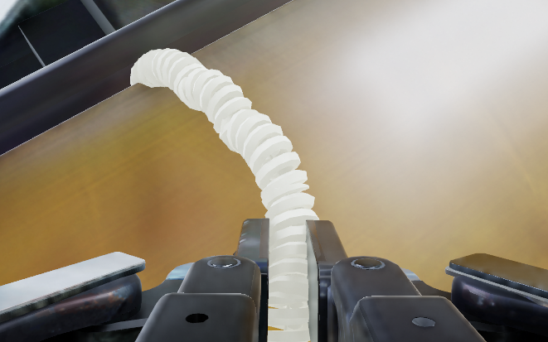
Distance of the coiled handset cord at column 157, row 66 from the lens, in cm? Roughly is fine. Answer: 18 centimetres
What is the depth value of point column 230, row 103, in cm? Roughly is fine. Answer: 15 centimetres
Point column 259, row 258 and point column 249, row 160: which of them is farther from the lens? Answer: Point column 249, row 160
Please tell me the depth of point column 219, row 256 as seen from the camera. I need it in cm. Roughly is fine. Answer: 9 centimetres
how far away is point column 206, row 108 from the camera in this shot
I need it in cm. Roughly is fine. Answer: 16 centimetres
How far from the camera would you say point column 109, row 258 is, in cm? Roughly is fine. Answer: 8 centimetres
If I'm looking through this camera, how far away is point column 459, row 294, in cm? Roughly is fine. Answer: 8 centimetres
